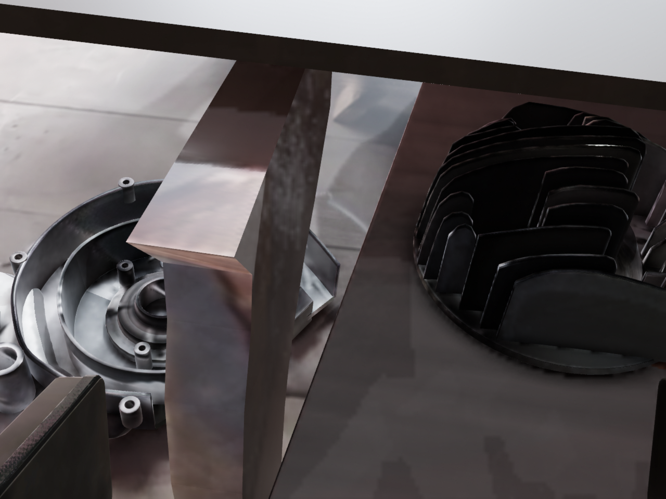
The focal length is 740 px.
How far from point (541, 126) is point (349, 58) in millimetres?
213

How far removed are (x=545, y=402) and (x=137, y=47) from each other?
219 mm

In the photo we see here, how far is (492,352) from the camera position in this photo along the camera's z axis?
0.329 m

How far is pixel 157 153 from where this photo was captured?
2.721 ft

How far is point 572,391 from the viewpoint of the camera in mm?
315

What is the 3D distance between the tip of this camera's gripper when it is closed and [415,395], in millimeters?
191

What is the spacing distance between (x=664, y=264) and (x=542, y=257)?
0.084 m

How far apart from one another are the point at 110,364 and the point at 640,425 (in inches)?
15.06

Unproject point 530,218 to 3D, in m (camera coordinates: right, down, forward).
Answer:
(0.087, -0.014, 0.326)

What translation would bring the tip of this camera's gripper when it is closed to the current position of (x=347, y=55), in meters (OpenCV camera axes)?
(-0.003, -0.075, 0.060)

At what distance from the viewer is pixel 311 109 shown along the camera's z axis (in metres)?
0.297

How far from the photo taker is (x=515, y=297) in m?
0.300

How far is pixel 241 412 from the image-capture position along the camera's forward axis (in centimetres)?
21.1

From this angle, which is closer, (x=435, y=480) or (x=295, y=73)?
(x=295, y=73)

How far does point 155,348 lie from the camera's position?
1.973 ft

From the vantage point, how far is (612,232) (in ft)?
0.992

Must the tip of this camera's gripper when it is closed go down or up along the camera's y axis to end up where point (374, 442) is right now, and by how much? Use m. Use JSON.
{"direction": "down", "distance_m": 0.050}

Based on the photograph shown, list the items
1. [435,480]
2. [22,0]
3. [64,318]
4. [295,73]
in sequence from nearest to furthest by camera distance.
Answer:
1. [22,0]
2. [295,73]
3. [435,480]
4. [64,318]

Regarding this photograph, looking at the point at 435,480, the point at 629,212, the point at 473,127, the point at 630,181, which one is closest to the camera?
the point at 435,480

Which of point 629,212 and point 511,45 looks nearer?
point 511,45

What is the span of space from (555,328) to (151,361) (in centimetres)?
37.6

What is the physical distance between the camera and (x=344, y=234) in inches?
30.02

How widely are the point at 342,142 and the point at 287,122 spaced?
0.664 metres

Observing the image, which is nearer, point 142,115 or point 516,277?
point 516,277

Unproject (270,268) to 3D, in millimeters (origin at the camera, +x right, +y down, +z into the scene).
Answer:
(-19, 6, 226)

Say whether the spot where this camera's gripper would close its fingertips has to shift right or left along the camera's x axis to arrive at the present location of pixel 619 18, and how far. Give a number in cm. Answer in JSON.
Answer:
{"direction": "right", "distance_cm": 7.3}

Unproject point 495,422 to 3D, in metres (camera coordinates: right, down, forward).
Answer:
(0.066, 0.071, 0.302)
